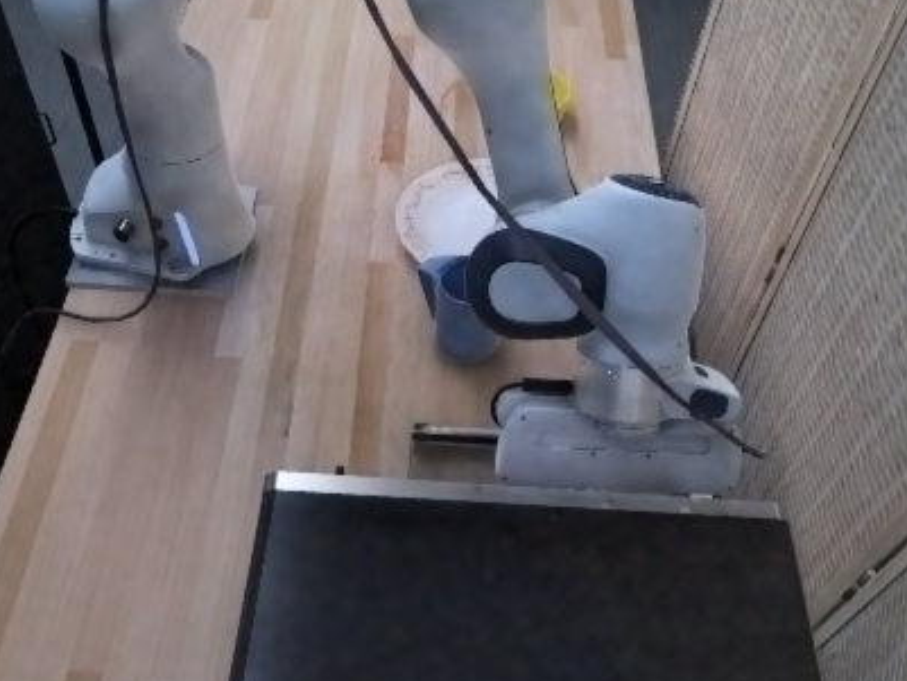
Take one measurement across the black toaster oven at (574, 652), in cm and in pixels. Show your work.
Physical size ≈ 40.8 cm
Edges: (237, 630), (818, 669)
Size in the image = √((818 - 237)² + (669 - 630)²) = 582 px
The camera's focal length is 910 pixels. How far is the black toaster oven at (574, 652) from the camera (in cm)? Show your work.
Depth = focal length · physical size / size in the image = 910 · 40.8 / 582 = 63.8 cm
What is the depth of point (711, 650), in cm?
64.5
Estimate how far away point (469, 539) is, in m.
0.693
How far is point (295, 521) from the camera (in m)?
0.699
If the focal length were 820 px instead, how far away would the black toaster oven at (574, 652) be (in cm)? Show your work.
Depth = focal length · physical size / size in the image = 820 · 40.8 / 582 = 57.5 cm
